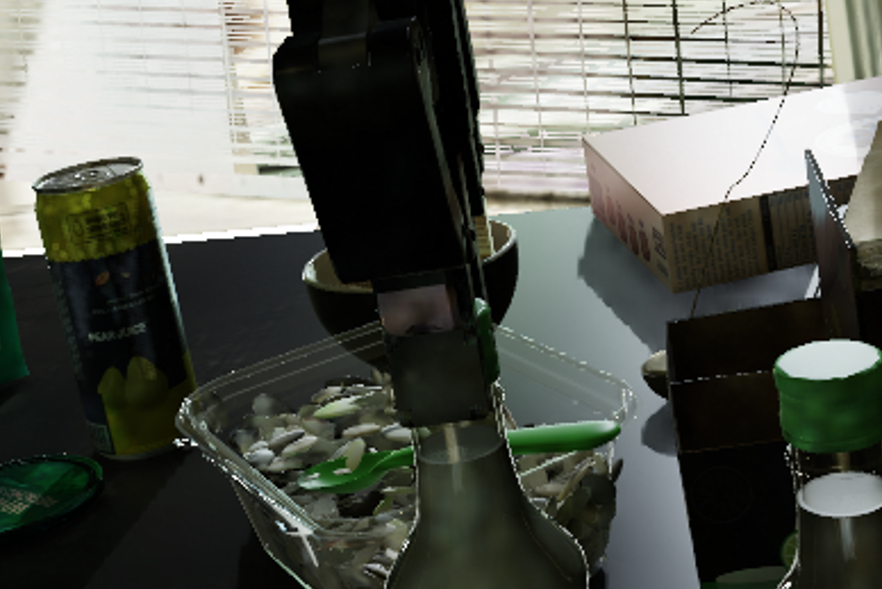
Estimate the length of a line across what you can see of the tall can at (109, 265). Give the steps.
Physical size ≈ 14.9 cm
Opposite edges: (84, 163), (155, 454)
Apparent size = √((155 − 84)² + (454 − 163)²) = 300 px
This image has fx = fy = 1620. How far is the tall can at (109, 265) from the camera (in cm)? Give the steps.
Distance from the camera = focal length × physical size / apparent size = 1620 × 14.9 / 300 = 80.5 cm
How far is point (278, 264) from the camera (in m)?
1.108
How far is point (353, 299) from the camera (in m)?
0.807
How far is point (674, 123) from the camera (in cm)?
108.1
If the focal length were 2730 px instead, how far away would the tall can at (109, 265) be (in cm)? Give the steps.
Distance from the camera = focal length × physical size / apparent size = 2730 × 14.9 / 300 = 135.6 cm
